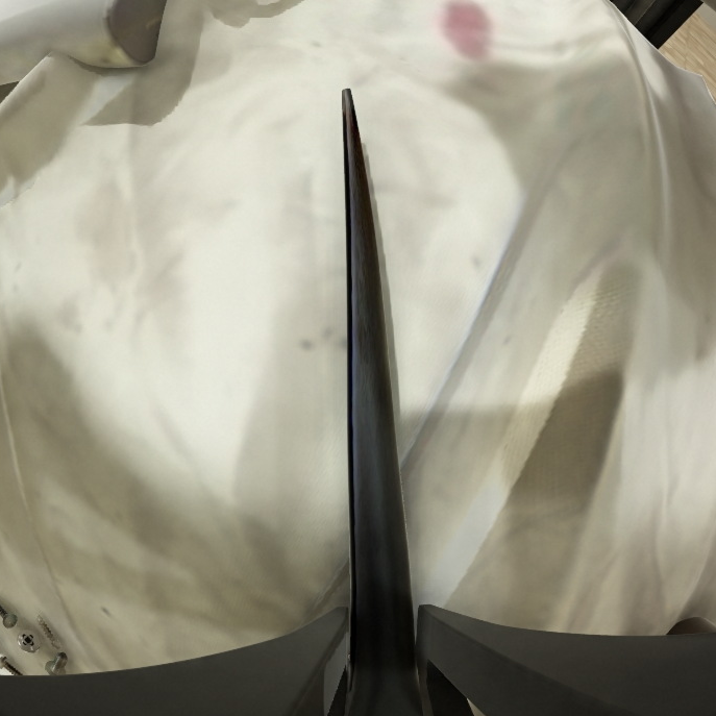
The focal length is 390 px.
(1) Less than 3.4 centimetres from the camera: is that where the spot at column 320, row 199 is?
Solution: No
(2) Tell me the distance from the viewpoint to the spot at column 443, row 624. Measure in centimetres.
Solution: 5.0 centimetres
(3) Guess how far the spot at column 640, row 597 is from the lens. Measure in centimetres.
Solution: 7.4 centimetres
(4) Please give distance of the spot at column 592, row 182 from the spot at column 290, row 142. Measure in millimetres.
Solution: 67 millimetres
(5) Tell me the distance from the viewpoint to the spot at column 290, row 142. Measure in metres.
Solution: 0.076 metres
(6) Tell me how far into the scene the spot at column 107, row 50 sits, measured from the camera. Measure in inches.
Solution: 2.4 inches
